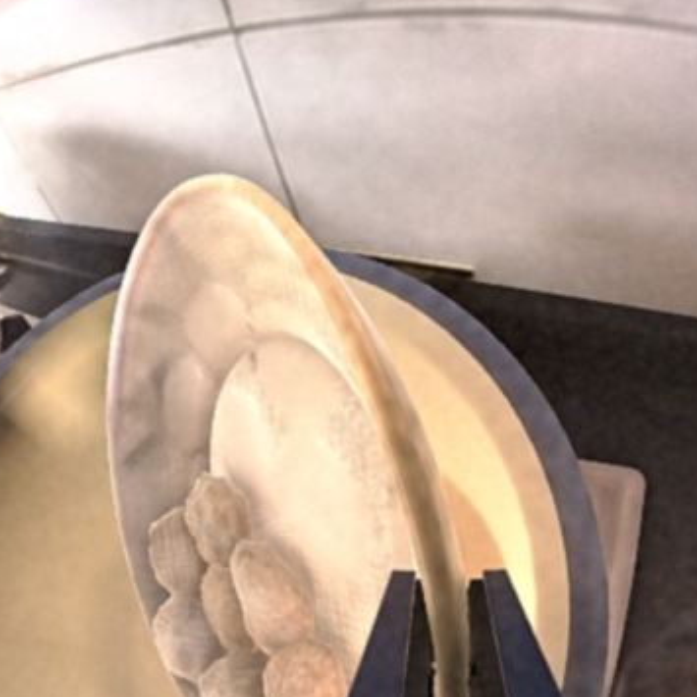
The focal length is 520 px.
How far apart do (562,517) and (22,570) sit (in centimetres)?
20.8

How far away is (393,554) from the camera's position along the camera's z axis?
0.10 meters

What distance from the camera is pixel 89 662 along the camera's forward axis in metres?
0.19

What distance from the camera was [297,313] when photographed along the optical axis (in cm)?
12.0

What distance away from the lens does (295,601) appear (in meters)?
0.12

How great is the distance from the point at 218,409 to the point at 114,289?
0.06m

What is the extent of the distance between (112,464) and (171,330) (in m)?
0.06

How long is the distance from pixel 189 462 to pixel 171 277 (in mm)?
68

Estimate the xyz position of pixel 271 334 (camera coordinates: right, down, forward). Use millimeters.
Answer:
(-21, -4, 143)

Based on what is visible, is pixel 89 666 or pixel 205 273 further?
pixel 89 666

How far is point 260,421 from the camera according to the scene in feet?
0.47

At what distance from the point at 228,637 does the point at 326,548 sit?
0.186 ft

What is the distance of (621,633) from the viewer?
20.5 centimetres

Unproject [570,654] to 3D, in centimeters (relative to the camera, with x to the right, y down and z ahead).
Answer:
(3.8, 5.8, 7.9)

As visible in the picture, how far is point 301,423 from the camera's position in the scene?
0.13 metres

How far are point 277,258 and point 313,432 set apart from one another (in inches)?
1.63

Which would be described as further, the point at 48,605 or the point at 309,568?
the point at 48,605

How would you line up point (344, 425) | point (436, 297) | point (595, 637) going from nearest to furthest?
1. point (595, 637)
2. point (344, 425)
3. point (436, 297)

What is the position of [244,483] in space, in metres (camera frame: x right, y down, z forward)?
(-0.032, 0.041, 0.153)

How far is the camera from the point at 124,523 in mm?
184

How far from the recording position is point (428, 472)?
0.06 meters

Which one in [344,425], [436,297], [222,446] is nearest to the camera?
[344,425]

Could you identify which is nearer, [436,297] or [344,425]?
[344,425]
